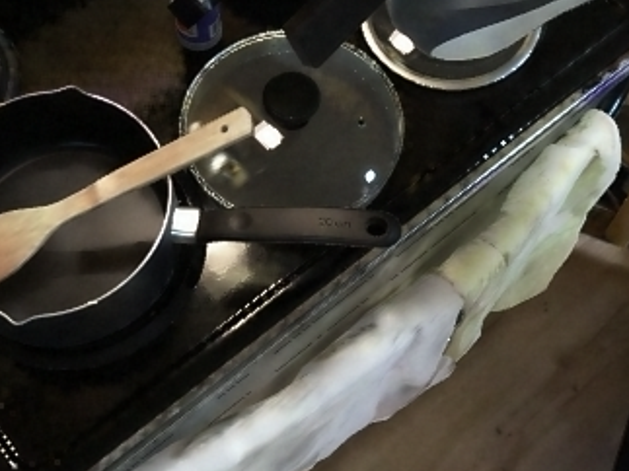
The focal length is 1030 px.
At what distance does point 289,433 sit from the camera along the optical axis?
950mm

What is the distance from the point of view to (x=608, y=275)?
6.274 ft

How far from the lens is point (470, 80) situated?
0.990 meters

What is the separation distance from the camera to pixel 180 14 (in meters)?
0.851

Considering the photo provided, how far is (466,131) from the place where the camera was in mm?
987

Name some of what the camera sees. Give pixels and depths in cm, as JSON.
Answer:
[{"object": "pale yellow towel", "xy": [536, 226], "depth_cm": 103.8}]

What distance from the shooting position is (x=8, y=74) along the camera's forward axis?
39.21 inches

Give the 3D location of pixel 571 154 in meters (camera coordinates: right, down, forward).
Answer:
(0.252, -0.082, 1.045)

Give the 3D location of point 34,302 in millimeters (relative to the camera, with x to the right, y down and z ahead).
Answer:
(-244, 58, 892)

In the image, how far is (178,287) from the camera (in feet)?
3.025

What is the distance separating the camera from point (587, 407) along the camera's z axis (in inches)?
71.61
